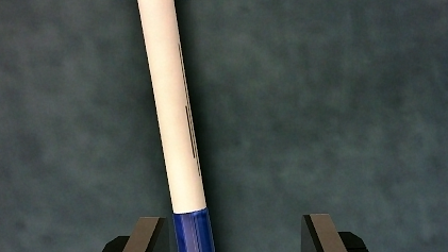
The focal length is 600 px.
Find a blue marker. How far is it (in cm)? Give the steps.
Pixel: (167, 54)
Endpoints: (156, 107), (189, 102)
Apparent size = sqrt((189 - 156)^2 + (107 - 102)^2) = 33 px
True size ≈ 1.4 cm
Depth = focal length * true size / apparent size = 600 * 1.4 / 33 = 25.5 cm
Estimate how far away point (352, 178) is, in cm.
26.6
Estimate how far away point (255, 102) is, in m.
0.262
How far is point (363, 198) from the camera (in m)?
0.267
